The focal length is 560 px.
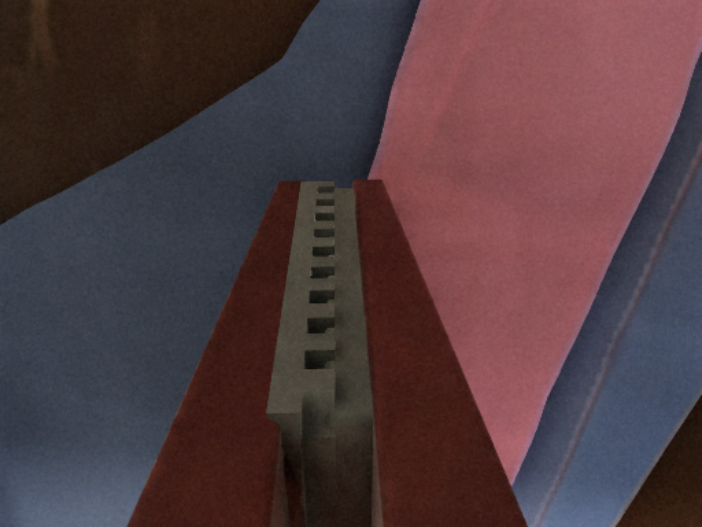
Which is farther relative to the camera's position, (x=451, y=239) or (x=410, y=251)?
(x=451, y=239)

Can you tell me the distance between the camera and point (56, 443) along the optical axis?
137 millimetres

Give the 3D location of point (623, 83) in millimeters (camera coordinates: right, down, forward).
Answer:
(54, -36, 111)

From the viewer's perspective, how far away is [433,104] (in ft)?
0.366

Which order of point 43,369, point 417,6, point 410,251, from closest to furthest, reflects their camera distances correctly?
point 410,251
point 417,6
point 43,369

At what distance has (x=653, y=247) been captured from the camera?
12.4 cm

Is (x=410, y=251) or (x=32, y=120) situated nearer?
(x=410, y=251)

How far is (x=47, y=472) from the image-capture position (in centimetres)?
13.9

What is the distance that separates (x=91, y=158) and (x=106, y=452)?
0.233 ft

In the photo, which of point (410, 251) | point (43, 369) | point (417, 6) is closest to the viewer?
point (410, 251)

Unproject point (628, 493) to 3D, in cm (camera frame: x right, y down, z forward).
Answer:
(7.0, 5.8, 14.1)

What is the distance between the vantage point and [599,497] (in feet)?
0.465

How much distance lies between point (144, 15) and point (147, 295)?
0.192 ft

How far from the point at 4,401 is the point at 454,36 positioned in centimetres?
13.0

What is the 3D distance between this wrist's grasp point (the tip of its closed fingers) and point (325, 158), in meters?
0.049

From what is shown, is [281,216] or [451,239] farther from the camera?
[451,239]

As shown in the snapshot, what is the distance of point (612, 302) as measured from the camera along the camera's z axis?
0.128 m

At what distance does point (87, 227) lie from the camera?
0.123 metres

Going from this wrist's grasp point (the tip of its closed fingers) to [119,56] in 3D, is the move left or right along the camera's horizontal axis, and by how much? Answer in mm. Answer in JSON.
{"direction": "left", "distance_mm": 45}

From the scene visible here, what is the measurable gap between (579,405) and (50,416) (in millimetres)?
127

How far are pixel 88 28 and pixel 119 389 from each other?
80 millimetres

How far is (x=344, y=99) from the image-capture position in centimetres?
11.5

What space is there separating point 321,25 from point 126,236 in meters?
0.061

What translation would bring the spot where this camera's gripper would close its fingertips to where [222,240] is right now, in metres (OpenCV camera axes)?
(-0.026, -0.003, 0.050)

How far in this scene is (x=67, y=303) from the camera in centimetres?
12.7

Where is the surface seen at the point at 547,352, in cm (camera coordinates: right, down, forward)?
(4.5, 2.0, 12.8)

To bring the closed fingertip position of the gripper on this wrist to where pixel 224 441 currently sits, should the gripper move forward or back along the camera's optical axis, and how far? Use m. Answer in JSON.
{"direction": "back", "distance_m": 0.042}
